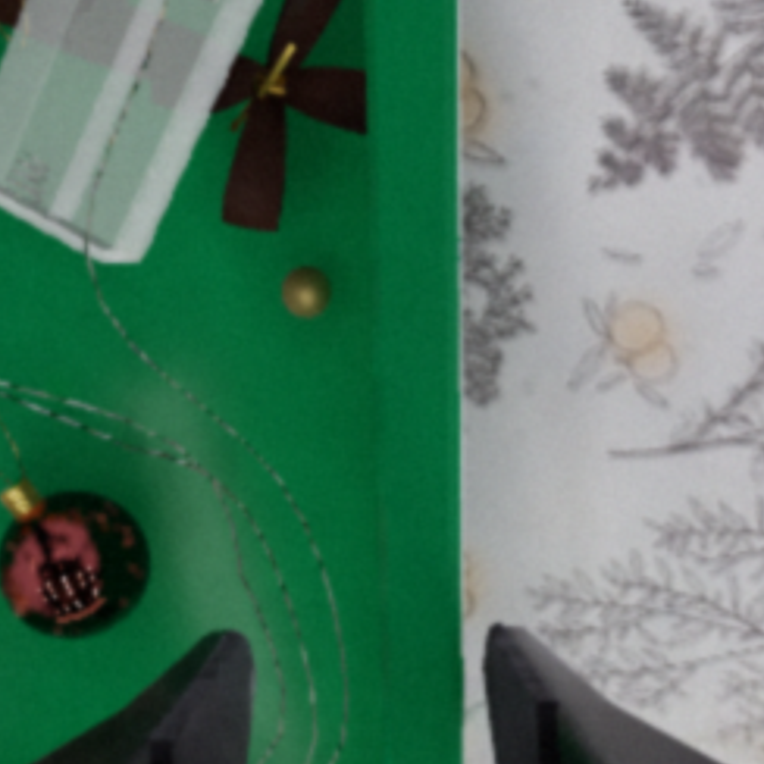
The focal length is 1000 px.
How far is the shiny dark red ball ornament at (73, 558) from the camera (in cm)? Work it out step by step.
Real size ≈ 2.8 cm
Opposite edges: (69, 638), (77, 492)
Size in the image = sqrt((77 - 69)^2 + (638 - 492)^2) = 146 px
Depth = focal length * real size / size in the image = 1000 * 2.8 / 146 = 19.2 cm
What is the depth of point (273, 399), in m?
0.204
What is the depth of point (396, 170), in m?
0.134
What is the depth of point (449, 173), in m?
0.133
